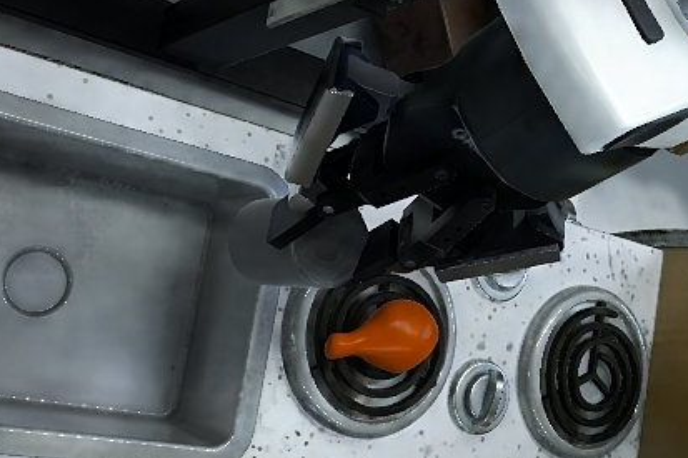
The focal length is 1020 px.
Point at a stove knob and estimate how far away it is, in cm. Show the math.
Position in the image: (483, 392)
Edges: (480, 373), (489, 424)
Size in the image = √((489 − 480)² + (424 − 373)²) = 52 px
True size ≈ 3.6 cm
Depth = focal length × true size ÷ size in the image = 1020 × 3.6 ÷ 52 = 70.6 cm
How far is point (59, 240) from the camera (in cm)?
62.1
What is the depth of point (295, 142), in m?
0.418
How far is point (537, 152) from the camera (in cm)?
36.2
